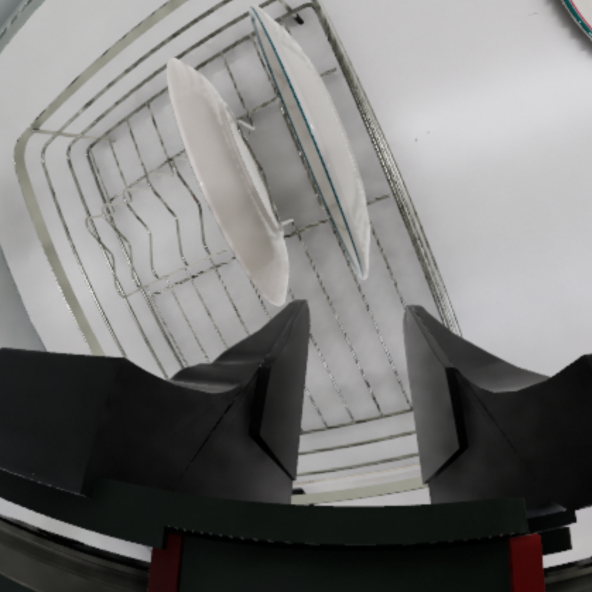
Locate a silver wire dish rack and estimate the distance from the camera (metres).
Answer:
(64, 286), 0.348 metres

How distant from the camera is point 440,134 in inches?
11.95

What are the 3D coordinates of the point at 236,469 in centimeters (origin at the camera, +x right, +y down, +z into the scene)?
(-1.2, 3.2, 7.2)

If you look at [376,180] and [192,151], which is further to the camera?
[376,180]

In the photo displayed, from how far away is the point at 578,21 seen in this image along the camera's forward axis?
0.696 ft

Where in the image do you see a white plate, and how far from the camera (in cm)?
(338,163), 17.1 cm

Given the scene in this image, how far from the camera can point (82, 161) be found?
0.429 m

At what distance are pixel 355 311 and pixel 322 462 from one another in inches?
7.91

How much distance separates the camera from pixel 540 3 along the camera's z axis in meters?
0.234

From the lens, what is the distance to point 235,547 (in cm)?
2.9

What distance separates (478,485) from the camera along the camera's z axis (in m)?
0.067

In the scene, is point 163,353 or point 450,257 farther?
point 163,353

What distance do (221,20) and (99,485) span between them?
1.319 ft

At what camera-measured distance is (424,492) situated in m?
0.436

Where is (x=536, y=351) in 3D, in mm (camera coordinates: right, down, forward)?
(220, 54, 338)

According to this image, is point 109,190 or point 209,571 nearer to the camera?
point 209,571

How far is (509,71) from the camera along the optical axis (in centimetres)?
26.5

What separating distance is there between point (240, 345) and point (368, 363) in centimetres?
31.1

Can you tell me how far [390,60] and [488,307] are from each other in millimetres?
229
